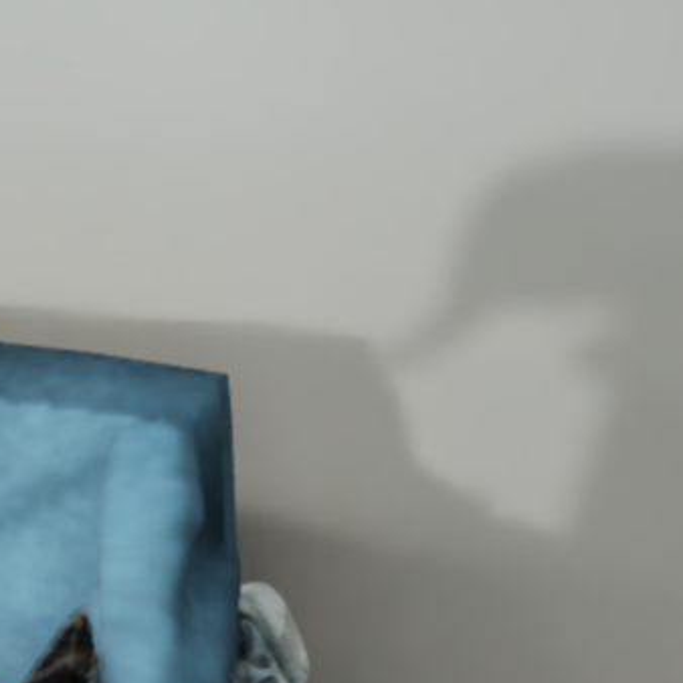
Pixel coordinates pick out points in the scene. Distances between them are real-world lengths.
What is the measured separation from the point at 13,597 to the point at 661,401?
4.24 inches

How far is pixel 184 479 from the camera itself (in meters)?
0.099

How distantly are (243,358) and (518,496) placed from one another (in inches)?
2.01

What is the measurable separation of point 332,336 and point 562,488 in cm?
4.5

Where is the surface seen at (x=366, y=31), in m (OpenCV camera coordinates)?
(0.004, -0.053, 0.169)

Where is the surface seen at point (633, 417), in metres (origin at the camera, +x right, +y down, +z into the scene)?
(0.047, 0.013, 0.165)

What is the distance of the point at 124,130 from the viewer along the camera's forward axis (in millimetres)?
166

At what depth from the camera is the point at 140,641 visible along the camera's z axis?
0.089m

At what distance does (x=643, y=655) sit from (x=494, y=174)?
0.083 m

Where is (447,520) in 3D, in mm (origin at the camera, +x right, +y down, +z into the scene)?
(17, 30, 162)

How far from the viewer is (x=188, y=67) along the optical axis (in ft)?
0.549

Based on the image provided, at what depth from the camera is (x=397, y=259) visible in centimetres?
16.6

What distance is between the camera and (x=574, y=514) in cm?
16.3

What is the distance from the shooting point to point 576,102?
0.553ft

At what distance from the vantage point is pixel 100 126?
0.166 meters

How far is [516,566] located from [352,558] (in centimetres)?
2.7

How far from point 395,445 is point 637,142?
0.064m

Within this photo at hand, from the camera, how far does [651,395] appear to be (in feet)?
0.542
